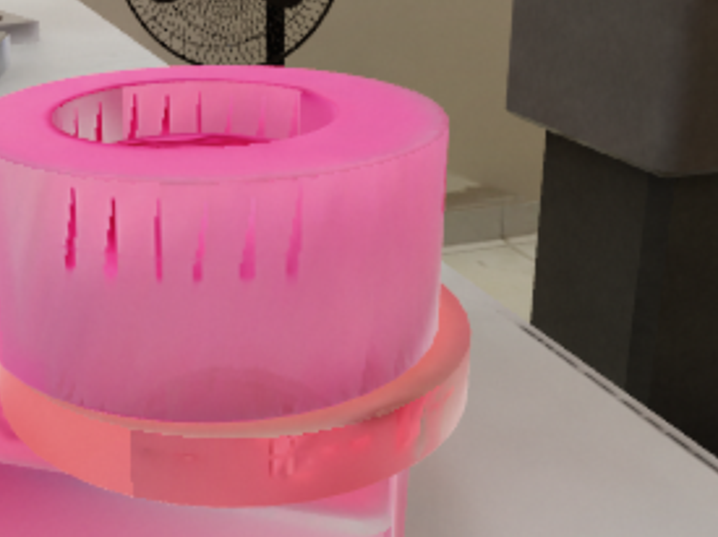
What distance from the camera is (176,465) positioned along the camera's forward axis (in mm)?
133

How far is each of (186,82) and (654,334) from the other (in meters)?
0.515

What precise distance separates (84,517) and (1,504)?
0.043 feet

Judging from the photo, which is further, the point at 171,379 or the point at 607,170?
the point at 607,170

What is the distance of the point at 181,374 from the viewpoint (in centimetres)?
13.1

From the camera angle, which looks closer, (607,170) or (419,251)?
(419,251)

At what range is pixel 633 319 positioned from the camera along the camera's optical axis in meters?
0.644

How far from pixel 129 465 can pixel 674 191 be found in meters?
0.523

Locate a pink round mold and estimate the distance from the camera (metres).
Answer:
(309, 181), 0.125 metres

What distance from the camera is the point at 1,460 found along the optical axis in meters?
0.142

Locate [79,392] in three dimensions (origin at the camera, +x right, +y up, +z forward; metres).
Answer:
(-0.038, -0.017, 0.134)

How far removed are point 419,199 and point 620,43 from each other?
1.576 ft

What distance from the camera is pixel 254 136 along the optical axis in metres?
0.178

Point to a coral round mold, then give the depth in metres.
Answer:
(426, 410), 0.146 metres

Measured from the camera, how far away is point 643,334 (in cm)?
64.5

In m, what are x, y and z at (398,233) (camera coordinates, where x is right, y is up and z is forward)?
(0.005, 0.005, 0.138)

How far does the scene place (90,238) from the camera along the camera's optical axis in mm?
125

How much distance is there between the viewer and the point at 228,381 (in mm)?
132

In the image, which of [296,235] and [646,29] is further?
[646,29]
